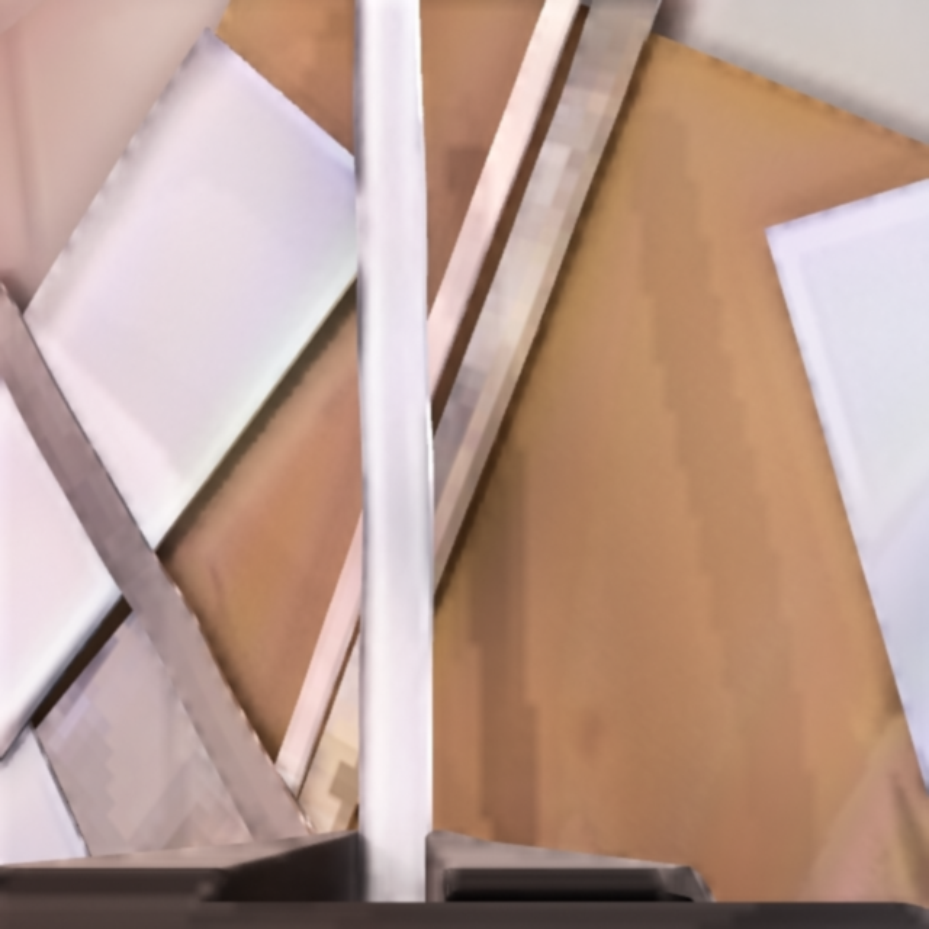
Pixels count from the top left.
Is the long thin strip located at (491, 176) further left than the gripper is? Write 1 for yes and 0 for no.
0
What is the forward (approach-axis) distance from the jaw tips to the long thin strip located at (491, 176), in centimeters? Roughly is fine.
7 centimeters
